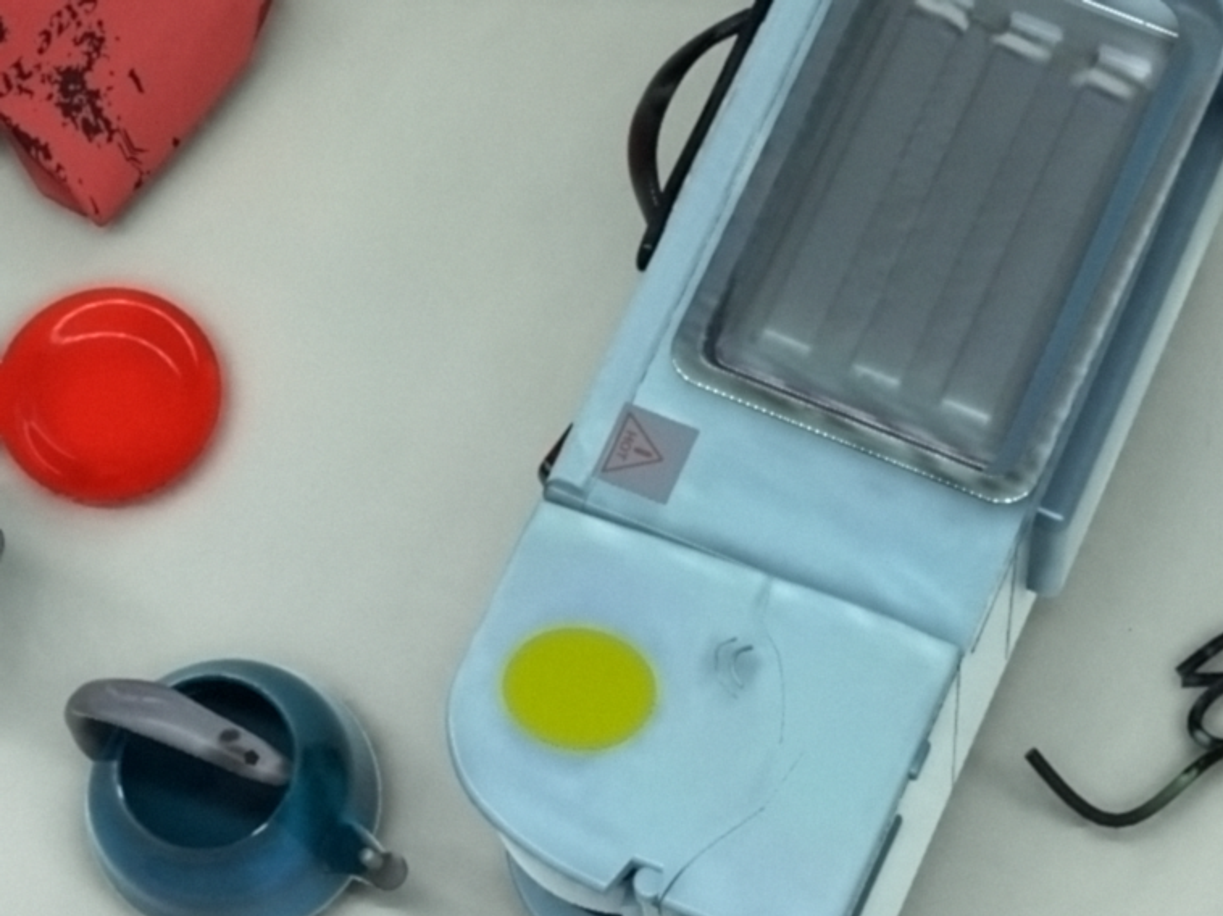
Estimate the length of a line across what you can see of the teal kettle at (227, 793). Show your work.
Actual size ≈ 12.4 cm
Opposite edges: (88, 835), (372, 750)
Size in pixels = √((372 - 88)² + (835 - 750)²) = 296 px
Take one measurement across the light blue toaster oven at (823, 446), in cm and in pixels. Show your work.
Actual size ≈ 20.5 cm
Opposite edges: (605, 354), (1076, 554)
Size in pixels = √((1076 - 605)² + (554 - 354)²) = 512 px
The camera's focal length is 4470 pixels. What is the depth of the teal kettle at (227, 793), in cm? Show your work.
Depth = focal length × actual size / size in pixels = 4470 × 12.4 / 296 = 187.3 cm
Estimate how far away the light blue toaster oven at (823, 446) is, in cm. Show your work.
Depth = focal length × actual size / size in pixels = 4470 × 20.5 / 512 = 179.0 cm
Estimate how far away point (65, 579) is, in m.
1.938
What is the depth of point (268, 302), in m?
1.970
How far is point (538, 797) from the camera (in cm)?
169.3
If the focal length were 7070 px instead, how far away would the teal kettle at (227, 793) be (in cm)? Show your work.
Depth = focal length × actual size / size in pixels = 7070 × 12.4 / 296 = 296.2 cm
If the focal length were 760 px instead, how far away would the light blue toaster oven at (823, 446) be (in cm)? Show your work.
Depth = focal length × actual size / size in pixels = 760 × 20.5 / 512 = 30.4 cm
